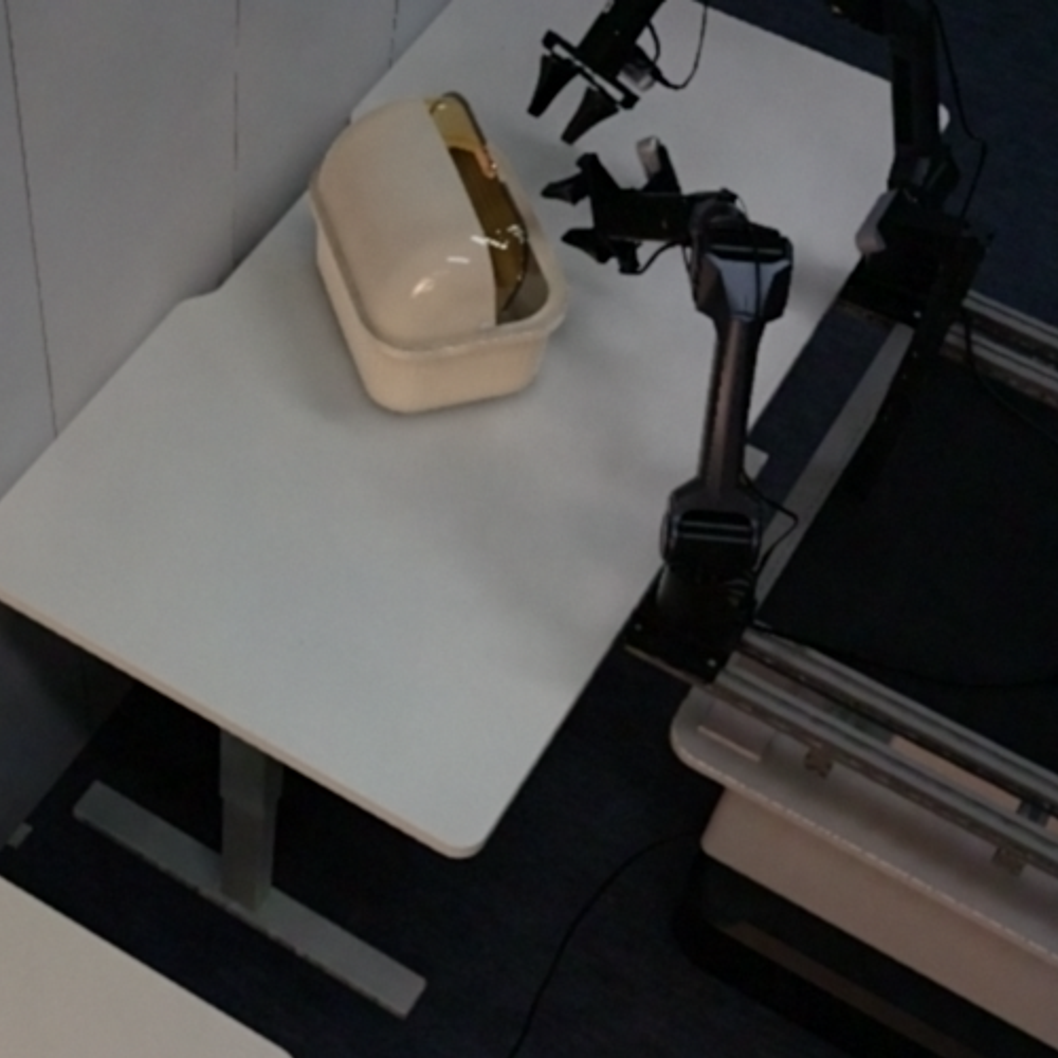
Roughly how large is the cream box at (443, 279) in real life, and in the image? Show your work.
True size ≈ 37.5 cm
Endpoints: (375, 108), (490, 396)
Size in pixels = √((490 - 375)² + (396 - 108)²) = 310 px
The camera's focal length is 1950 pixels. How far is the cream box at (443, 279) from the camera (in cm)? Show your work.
Distance from the camera = focal length · true size / size in pixels = 1950 · 37.5 / 310 = 235.9 cm
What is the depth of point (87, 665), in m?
2.837
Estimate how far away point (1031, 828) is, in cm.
204.5
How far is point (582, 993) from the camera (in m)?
2.793
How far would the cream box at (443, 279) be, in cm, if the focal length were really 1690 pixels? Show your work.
Distance from the camera = focal length · true size / size in pixels = 1690 · 37.5 / 310 = 204.4 cm
